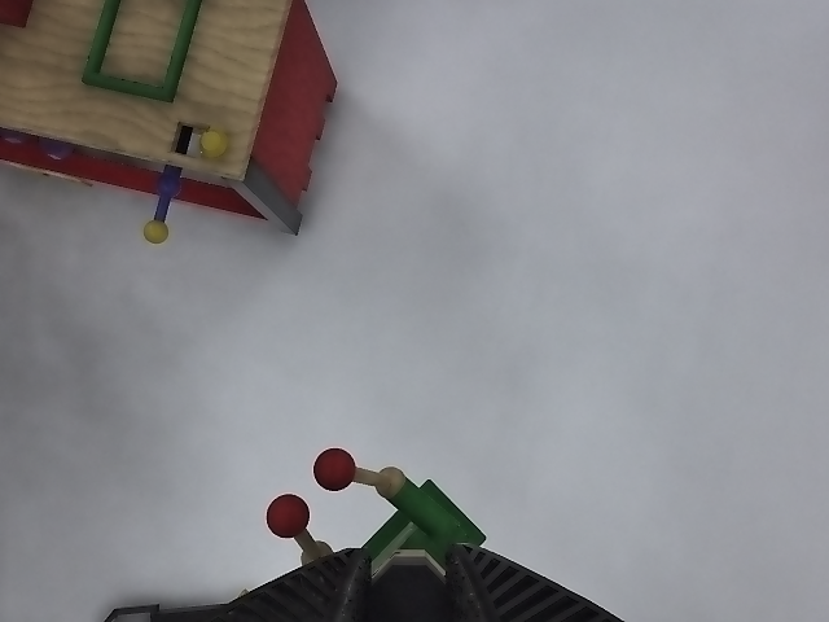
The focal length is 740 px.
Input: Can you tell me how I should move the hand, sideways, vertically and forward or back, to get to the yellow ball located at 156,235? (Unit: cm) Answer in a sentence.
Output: In the end effector's own frame, reaching the yellow ball located at 156,235 takes a move of 8.4cm left, 3.3cm up and 12.8cm forward.
